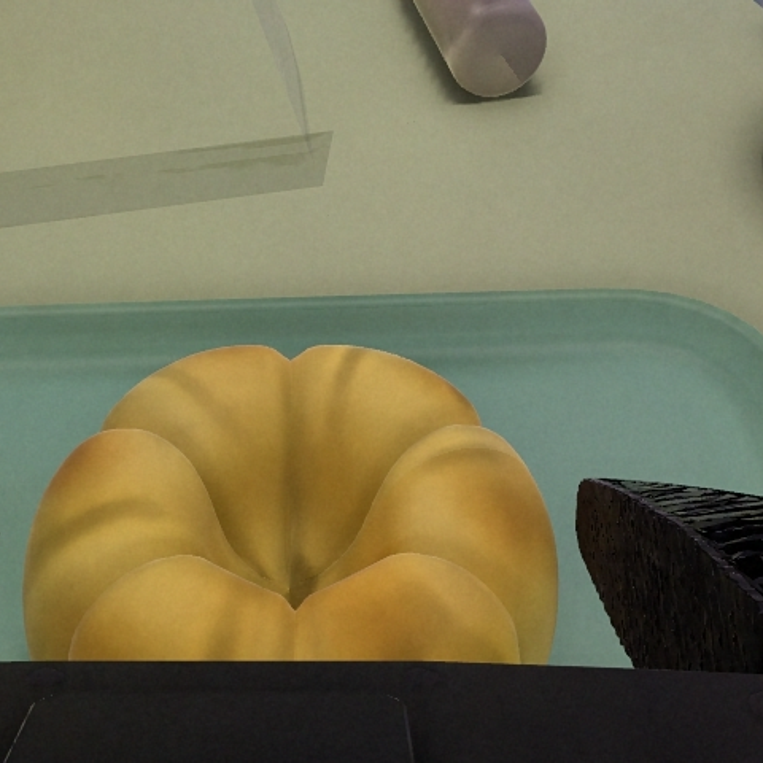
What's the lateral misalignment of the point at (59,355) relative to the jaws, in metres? 0.056 metres left
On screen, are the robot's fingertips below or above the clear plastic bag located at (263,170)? below
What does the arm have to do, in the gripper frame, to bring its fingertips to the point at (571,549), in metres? 0.057 metres right / 0.024 metres down / 0.027 metres forward
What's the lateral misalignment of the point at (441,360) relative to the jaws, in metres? 0.034 metres right
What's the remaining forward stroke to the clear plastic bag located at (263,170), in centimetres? 12.1 centimetres
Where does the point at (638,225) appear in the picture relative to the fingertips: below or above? above
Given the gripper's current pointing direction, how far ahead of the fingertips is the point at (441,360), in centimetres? 7.2 centimetres
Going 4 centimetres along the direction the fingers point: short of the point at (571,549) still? nope
